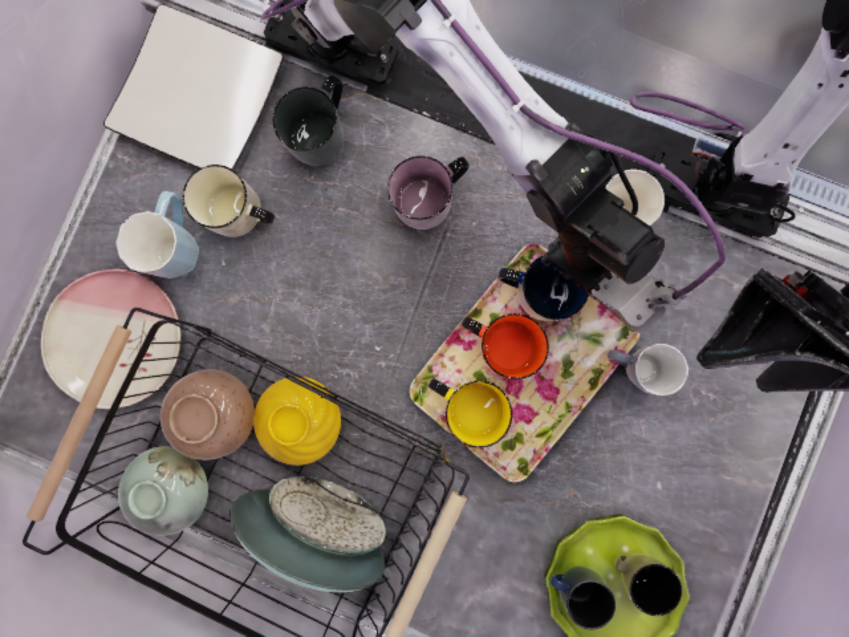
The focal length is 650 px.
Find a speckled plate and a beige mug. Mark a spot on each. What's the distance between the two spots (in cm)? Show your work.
Speckled plate: at (311, 514), depth ≈ 88.8 cm
Beige mug: at (226, 202), depth ≈ 97.8 cm
Difference across the image ≈ 46.6 cm
Depth difference = 97.8 − 88.8 = 9.0 cm
Straight-line distance = √(difference across the image² + depth difference²) = √(46.6² + 9.0²) = 47.5 cm
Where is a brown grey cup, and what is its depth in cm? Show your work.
Location: (653, 576)
Opposite edges: (627, 592), (672, 569)
Span in pixels = √((672 − 627)² + (592 − 569)²) = 51 px
Physical span ≈ 6.5 cm
Distance from the camera = focal length × physical span / span in pixels = 650 × 6.5 / 51 = 82.8 cm
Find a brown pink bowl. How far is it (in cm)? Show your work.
Location: (218, 409)
Opposite edges: (187, 375), (227, 455)
Span in pixels = √((227 − 187)² + (455 − 375)²) = 89 px
Physical span ≈ 12.4 cm
Distance from the camera = focal length × physical span / span in pixels = 650 × 12.4 / 89 = 90.6 cm
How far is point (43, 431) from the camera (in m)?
0.973
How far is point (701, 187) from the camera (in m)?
0.911
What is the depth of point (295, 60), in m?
0.994
